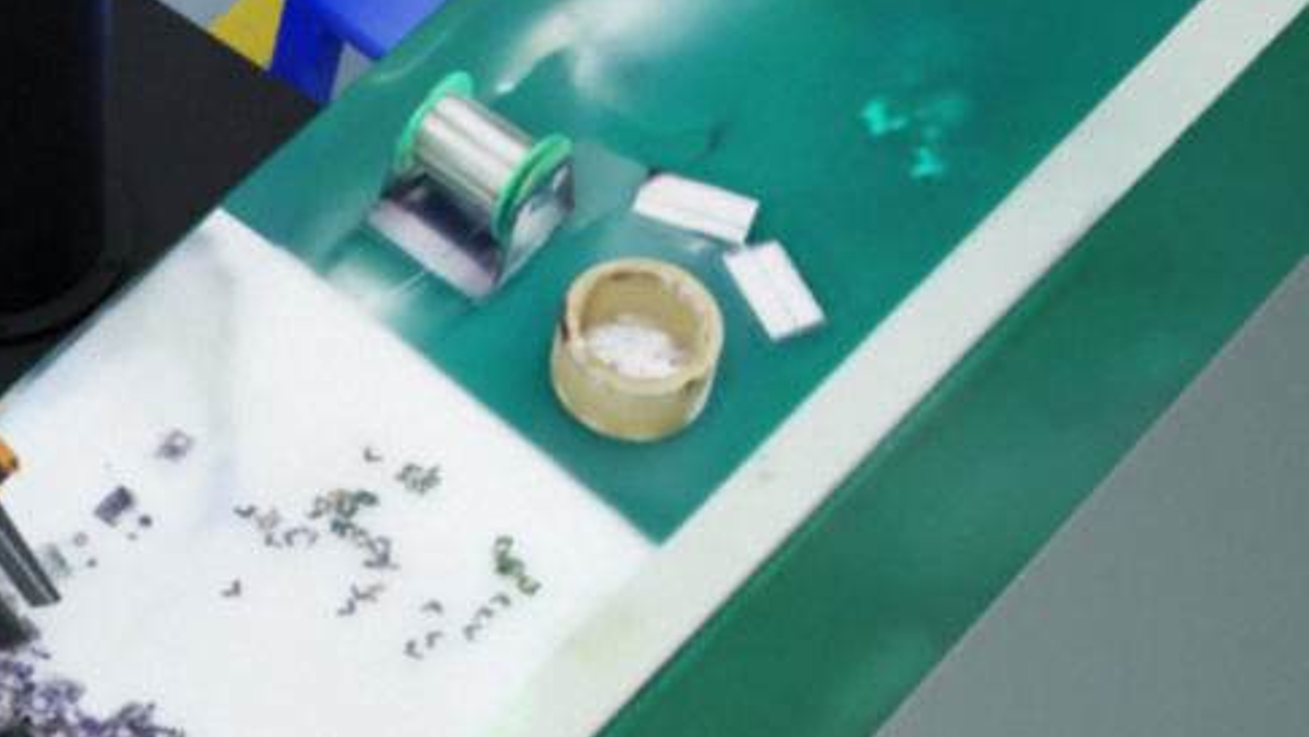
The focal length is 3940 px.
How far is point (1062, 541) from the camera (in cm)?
92.5
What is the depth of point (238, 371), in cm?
218.9
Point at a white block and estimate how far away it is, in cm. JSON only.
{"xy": [692, 211], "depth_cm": 226.9}
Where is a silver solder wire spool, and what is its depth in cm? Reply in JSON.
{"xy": [479, 163], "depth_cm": 219.7}
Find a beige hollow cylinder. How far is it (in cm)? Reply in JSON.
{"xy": [603, 371], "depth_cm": 215.1}
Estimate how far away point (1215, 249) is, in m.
2.30
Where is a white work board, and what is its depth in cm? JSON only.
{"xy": [244, 695], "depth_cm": 207.9}
